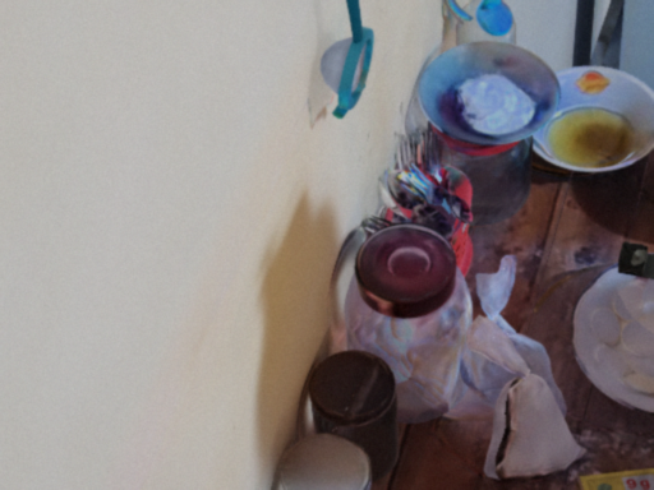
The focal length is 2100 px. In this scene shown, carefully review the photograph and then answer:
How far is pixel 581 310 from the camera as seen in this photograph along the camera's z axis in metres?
2.279

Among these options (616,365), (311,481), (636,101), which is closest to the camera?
(311,481)

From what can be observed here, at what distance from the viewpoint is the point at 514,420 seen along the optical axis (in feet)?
6.928

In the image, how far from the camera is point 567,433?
216.2cm

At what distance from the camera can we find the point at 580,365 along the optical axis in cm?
223.0

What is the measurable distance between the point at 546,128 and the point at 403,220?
26.0cm

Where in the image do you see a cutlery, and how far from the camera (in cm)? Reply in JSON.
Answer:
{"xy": [440, 184], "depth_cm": 230.0}

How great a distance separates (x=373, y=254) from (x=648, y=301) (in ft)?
1.188

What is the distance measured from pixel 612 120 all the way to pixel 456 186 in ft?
0.815

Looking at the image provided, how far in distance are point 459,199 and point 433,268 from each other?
0.173 m

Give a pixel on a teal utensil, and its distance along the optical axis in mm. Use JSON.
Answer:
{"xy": [354, 65], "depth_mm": 1869}

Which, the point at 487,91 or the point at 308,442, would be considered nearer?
the point at 308,442

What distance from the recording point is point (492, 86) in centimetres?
233.2

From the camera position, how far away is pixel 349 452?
2.096 m

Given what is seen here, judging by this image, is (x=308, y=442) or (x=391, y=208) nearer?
(x=308, y=442)

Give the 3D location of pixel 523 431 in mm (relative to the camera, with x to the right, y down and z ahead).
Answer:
(198, 189, 2122)

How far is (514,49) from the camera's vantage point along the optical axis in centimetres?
235.1

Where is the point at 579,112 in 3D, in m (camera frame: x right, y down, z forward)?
(0.297, -0.156, 2.477)

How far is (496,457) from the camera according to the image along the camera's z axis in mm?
2159
